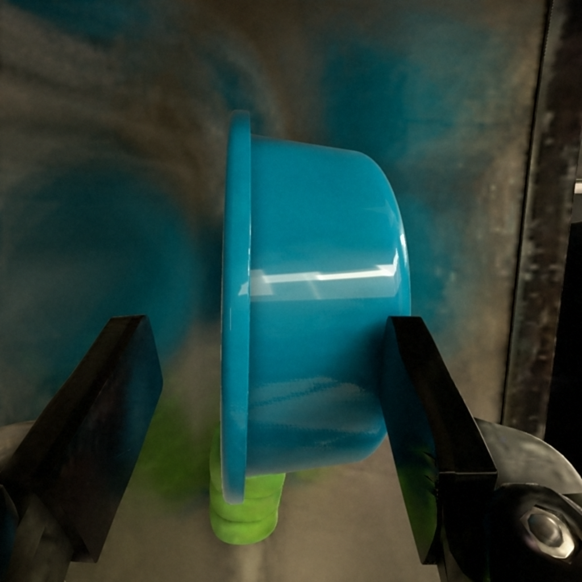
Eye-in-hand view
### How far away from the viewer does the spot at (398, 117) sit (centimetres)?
15.0 centimetres

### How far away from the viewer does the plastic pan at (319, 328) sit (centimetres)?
8.1 centimetres

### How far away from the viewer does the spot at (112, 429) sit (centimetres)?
6.1 centimetres

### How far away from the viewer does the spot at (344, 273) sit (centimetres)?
8.3 centimetres

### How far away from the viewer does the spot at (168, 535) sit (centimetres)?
17.6 centimetres

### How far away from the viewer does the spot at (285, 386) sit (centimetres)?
8.1 centimetres

